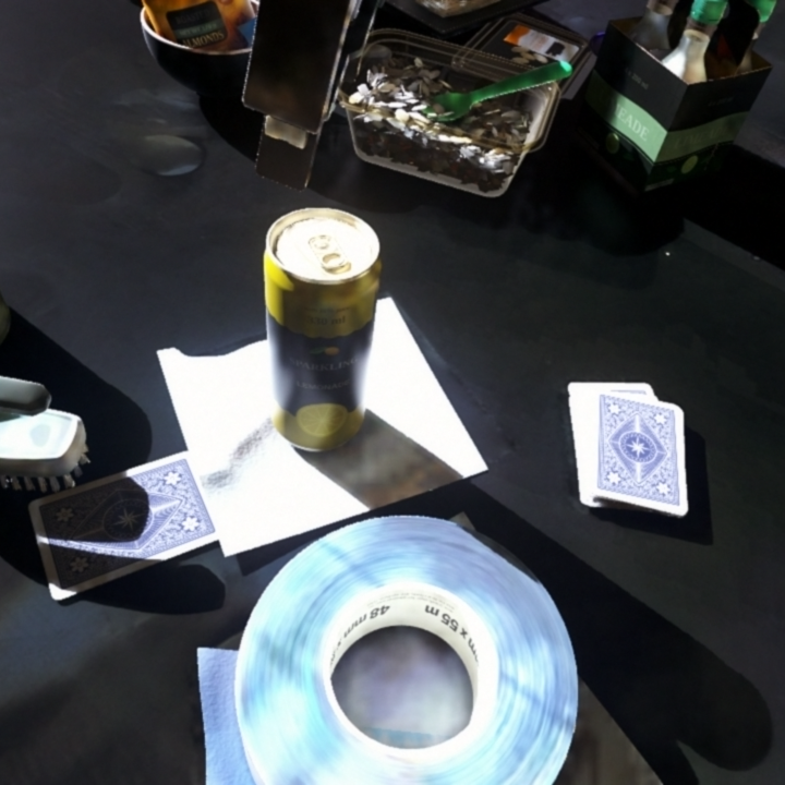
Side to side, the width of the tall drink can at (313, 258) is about 6 cm.
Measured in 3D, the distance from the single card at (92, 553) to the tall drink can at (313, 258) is 20 cm.
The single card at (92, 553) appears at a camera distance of 39 cm.
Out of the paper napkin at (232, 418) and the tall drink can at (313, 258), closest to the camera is the tall drink can.
